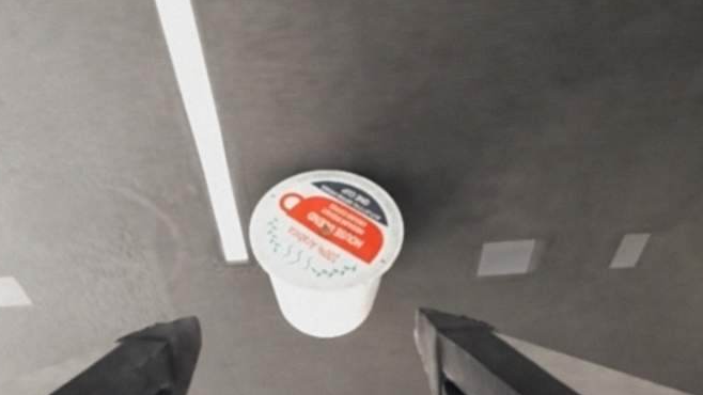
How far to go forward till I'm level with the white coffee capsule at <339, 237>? ~3 cm
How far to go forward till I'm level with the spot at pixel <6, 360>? ~10 cm
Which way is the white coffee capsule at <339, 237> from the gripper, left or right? Right
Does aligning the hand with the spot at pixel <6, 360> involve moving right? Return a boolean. False
